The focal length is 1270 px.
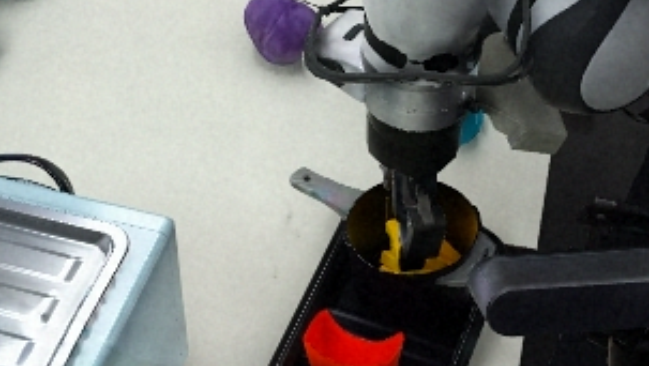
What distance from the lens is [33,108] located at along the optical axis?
1.30 meters

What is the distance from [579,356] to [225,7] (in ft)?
1.85

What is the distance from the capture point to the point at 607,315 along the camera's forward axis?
64.5 cm

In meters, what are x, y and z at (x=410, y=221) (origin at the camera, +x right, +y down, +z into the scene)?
(0.066, 0.030, 0.978)

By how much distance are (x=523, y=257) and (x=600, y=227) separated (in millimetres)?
531

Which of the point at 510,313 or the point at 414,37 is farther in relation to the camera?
the point at 414,37

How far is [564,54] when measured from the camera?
0.81 meters

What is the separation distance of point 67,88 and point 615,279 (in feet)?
2.64

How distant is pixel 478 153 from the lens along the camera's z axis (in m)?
1.26

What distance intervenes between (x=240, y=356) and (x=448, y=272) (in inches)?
7.71

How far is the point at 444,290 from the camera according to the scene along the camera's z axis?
1.06 meters

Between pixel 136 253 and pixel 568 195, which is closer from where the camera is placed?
pixel 136 253

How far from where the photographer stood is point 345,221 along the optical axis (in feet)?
3.56

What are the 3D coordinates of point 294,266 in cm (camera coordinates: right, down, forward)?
(-2.7, 7.6, 116.1)

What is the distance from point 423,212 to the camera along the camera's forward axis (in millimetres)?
978

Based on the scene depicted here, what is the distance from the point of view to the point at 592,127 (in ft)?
7.80

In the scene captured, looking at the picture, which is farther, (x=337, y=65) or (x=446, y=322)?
(x=446, y=322)
